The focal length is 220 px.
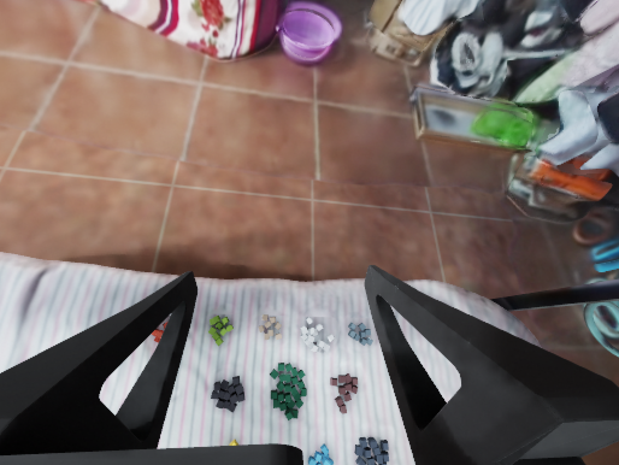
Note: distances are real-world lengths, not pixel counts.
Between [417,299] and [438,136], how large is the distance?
150.9 cm

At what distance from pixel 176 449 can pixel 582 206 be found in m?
1.855

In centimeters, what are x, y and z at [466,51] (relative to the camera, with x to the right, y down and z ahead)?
(82.3, -98.6, 133.7)

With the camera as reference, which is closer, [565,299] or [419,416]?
[419,416]

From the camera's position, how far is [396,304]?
92 mm

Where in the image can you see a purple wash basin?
(307, 34)

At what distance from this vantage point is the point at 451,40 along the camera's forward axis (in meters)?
1.458

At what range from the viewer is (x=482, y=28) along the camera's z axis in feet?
4.544

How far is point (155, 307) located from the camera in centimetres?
7.5

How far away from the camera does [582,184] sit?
1.178 m

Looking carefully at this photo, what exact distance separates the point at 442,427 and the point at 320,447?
0.397m

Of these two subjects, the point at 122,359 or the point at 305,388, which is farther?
the point at 305,388

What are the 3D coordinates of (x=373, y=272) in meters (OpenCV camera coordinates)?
(0.028, 0.020, 0.111)

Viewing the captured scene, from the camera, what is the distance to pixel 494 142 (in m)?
1.475

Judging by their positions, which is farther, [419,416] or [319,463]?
[319,463]

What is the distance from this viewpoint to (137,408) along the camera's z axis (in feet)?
0.249

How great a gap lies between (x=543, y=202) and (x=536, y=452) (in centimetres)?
167.5

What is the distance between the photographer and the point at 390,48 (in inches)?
59.61
